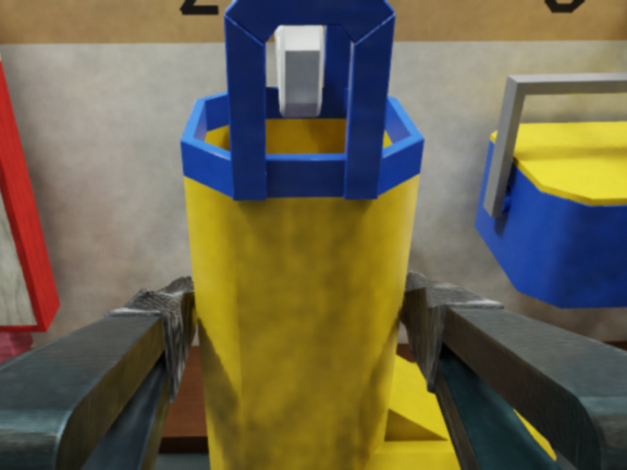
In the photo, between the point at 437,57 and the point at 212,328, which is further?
the point at 437,57

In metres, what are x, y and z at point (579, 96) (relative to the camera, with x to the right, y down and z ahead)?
(0.118, -0.062, 0.262)

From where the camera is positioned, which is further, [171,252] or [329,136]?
[171,252]

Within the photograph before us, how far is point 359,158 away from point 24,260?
19.1cm

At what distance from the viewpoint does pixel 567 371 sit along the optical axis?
8.6 cm

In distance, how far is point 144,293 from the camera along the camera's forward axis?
125 mm

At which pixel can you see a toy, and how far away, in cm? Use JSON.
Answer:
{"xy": [591, 268], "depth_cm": 21.0}

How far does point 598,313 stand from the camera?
32.6 cm

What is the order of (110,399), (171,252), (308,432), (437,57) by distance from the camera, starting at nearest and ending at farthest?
(110,399) < (308,432) < (437,57) < (171,252)

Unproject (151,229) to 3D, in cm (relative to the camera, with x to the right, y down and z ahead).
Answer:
(-8.1, -0.3, 27.9)

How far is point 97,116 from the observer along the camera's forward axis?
0.815ft

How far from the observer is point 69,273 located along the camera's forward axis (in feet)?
0.945

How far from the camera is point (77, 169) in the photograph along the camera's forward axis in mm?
260

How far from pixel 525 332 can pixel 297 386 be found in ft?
0.181

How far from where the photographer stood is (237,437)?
145mm

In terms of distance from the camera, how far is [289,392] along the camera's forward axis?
136 millimetres

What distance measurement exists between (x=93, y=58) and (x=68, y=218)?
0.266 ft

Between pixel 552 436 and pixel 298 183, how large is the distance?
5.9 centimetres
